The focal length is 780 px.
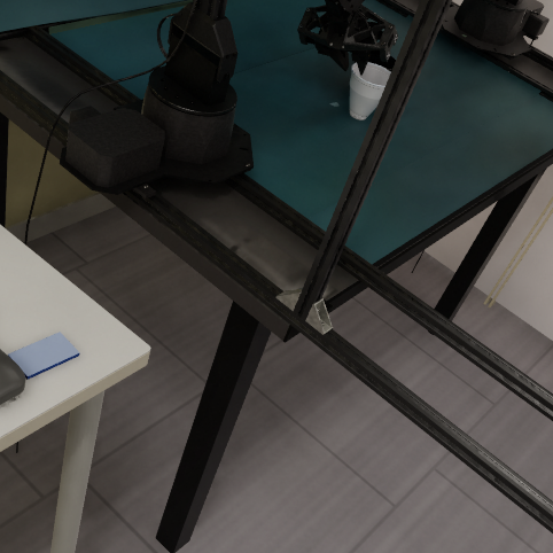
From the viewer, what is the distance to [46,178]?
6.473 ft

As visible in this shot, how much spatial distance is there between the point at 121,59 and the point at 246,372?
0.586 meters

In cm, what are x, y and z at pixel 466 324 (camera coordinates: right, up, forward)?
(54.8, -14.6, 230.0)

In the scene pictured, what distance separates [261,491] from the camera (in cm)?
164.4

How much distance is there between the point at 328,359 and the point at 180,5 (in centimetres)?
92.5

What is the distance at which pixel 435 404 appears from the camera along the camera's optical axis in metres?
2.007

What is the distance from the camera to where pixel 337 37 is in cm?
128.2

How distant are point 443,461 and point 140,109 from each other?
115.3 centimetres

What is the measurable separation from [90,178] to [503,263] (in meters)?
1.597

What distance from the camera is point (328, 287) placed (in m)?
1.041

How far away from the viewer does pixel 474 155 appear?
1434 mm

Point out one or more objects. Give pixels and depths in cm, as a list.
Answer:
- notepad (39, 363): 81.8 cm

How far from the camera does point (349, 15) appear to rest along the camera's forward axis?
123.4 cm

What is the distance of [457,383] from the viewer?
2091 mm

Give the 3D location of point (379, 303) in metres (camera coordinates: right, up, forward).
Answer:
(0.291, -0.084, 2.260)

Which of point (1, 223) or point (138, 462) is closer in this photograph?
point (1, 223)
